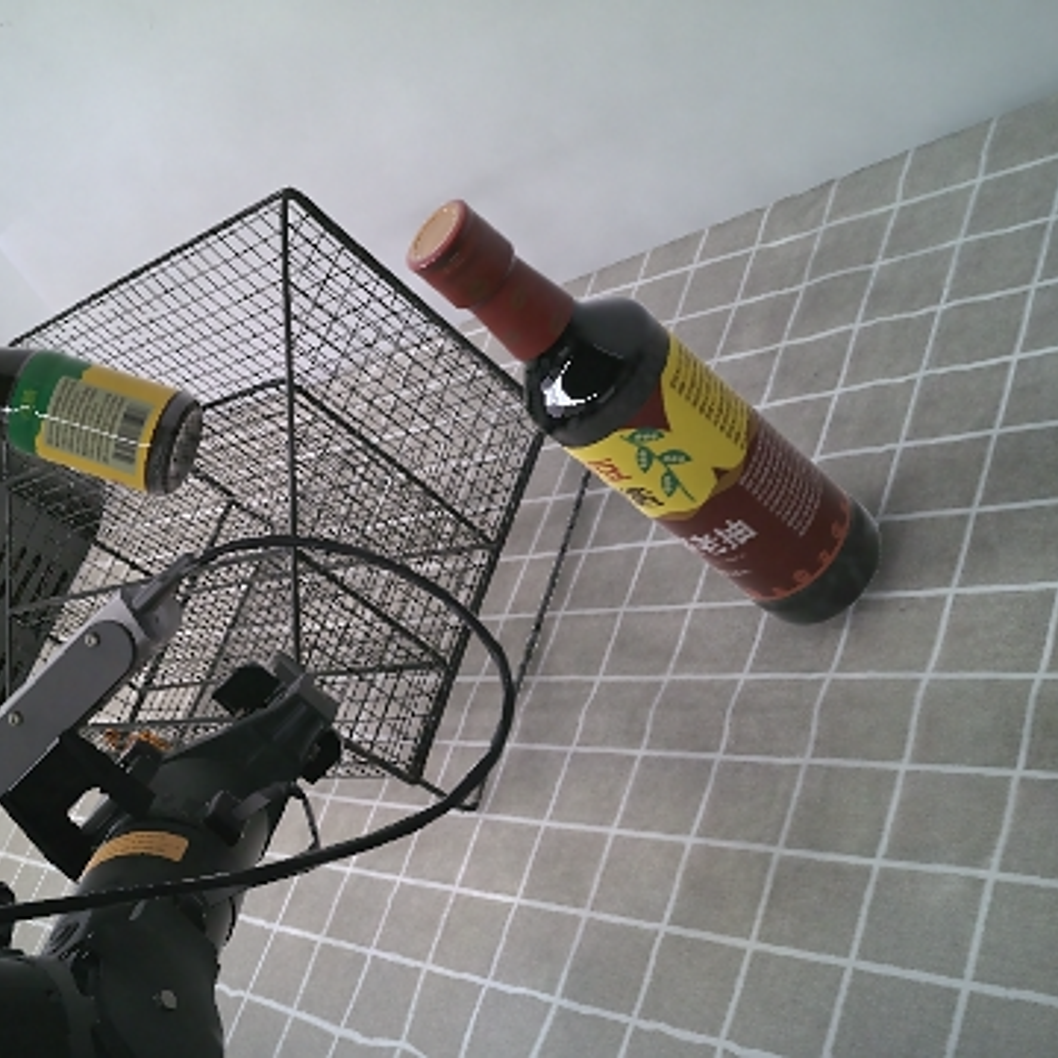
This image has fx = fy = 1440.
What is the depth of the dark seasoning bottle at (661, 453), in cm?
57.0
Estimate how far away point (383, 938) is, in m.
0.734
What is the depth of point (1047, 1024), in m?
0.462
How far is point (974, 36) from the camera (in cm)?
68.8
